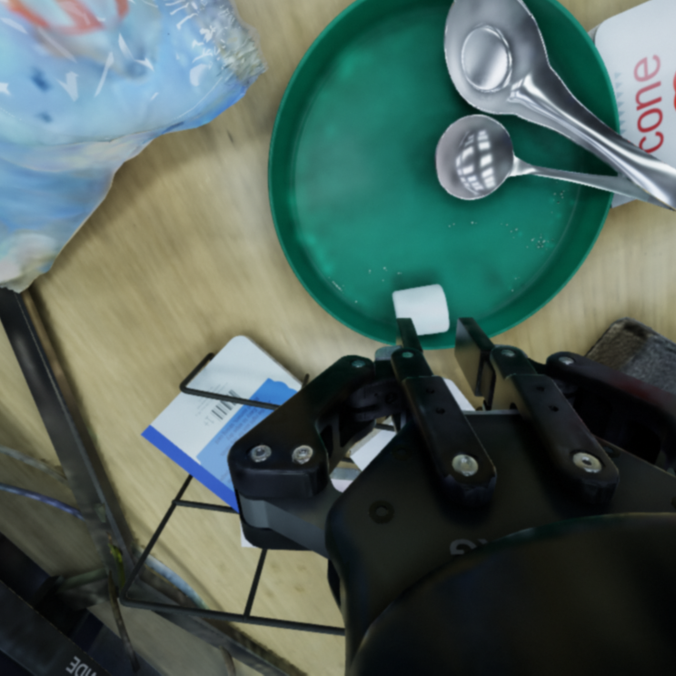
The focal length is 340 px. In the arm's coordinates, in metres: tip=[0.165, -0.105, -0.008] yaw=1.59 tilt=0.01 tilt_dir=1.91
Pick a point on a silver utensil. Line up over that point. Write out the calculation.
Silver utensil: at (511, 62)
Going straight down, the gripper lands at: (423, 313)
Offset right in the picture ≈ 0.042 m
Offset up in the picture ≈ 0.125 m
Picture right, in the arm's axes = (cos(yaw), sin(yaw)) = (cos(1.59), sin(1.59)) = (-0.019, 1.000)
Picture up, in the arm's axes = (-sin(yaw), cos(yaw)) = (-1.000, -0.019)
Move = offset right · picture right + offset up · picture up = 0.042 · (-0.019, 1.000) + 0.125 · (-1.000, -0.019) = (-0.126, 0.040) m
Target = tip + move = (0.165, -0.105) + (-0.126, 0.040) = (0.039, -0.065) m
Distance to move = √((-0.126)² + 0.040²) = 0.132 m
Lined up before the move (within 0.02 m)? 0.132 ≥ 0.02, so no
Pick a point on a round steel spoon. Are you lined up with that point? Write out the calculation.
Round steel spoon: at (468, 157)
Going straight down, the gripper lands at: (423, 313)
Offset right in the picture ≈ 0.025 m
Offset up in the picture ≈ 0.082 m
Picture right, in the arm's axes = (cos(yaw), sin(yaw)) = (cos(1.59), sin(1.59)) = (-0.019, 1.000)
Picture up, in the arm's axes = (-sin(yaw), cos(yaw)) = (-1.000, -0.019)
Move = offset right · picture right + offset up · picture up = 0.025 · (-0.019, 1.000) + 0.082 · (-1.000, -0.019) = (-0.082, 0.023) m
Target = tip + move = (0.165, -0.105) + (-0.082, 0.023) = (0.083, -0.082) m
Distance to move = √((-0.082)² + 0.023²) = 0.085 m
Lined up (within 0.02 m)? 0.085 ≥ 0.02, so no
